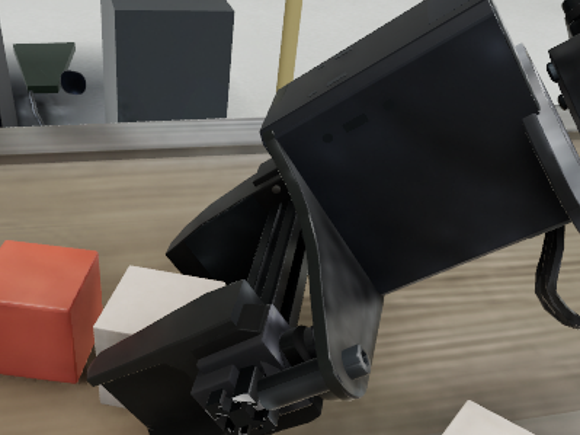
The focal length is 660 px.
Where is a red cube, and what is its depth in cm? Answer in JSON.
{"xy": [18, 328], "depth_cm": 18.0}
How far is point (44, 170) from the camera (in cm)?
29.0
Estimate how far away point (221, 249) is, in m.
0.195
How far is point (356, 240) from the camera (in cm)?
13.9
